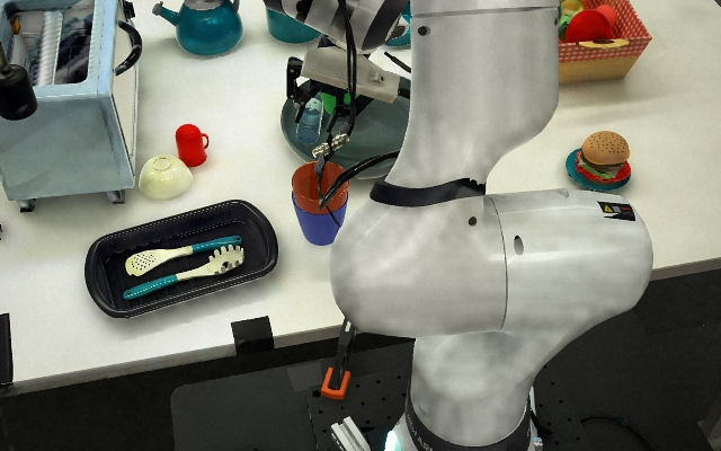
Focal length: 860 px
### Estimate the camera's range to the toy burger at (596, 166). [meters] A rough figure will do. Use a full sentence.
The toy burger at (596, 166) is at a depth of 1.3 m.

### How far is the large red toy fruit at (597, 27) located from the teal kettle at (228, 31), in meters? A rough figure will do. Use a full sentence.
Going straight from the large red toy fruit at (597, 27) to the teal kettle at (228, 31) covers 0.6 m.

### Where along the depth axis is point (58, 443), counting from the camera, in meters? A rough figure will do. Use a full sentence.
The distance between the lens and point (58, 443) is 1.9 m.

